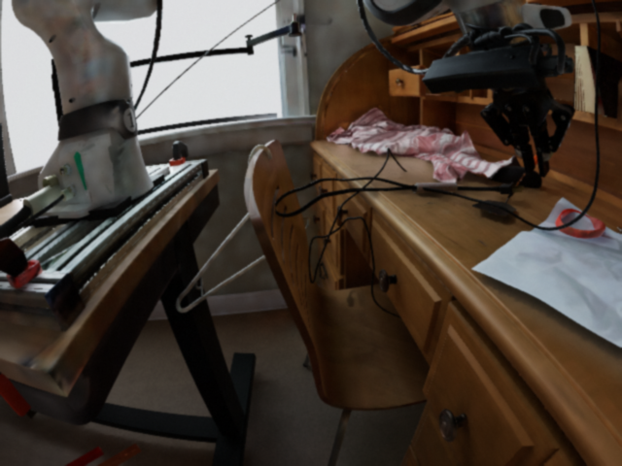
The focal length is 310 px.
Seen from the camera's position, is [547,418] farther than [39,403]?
No

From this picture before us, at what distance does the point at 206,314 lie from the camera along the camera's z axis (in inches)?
22.04

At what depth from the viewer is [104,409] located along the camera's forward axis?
694 millimetres

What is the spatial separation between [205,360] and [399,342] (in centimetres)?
42.2

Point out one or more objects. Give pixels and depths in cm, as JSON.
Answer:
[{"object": "white coat hanger", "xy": [203, 269], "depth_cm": 48.5}, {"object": "striped red cloth", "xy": [410, 141], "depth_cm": 71.0}, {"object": "black power cord", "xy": [444, 187], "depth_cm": 44.1}]

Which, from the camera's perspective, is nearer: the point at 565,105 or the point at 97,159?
the point at 565,105

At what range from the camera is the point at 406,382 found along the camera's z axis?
55.2cm

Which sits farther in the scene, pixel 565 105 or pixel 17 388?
pixel 565 105

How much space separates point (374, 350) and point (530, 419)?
0.511 meters

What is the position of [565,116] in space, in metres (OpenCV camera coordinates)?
(0.276, -0.127, 0.238)

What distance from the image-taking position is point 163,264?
40.0 centimetres

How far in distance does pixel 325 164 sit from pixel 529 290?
0.730 m

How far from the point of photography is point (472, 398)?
21.5cm

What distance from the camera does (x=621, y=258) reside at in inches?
8.82

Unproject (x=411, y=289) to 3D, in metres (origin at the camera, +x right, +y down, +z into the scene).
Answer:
(0.123, 0.070, 0.361)

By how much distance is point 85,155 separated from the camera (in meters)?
0.320

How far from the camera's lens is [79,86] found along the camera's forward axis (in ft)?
0.961

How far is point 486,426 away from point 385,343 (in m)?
0.477
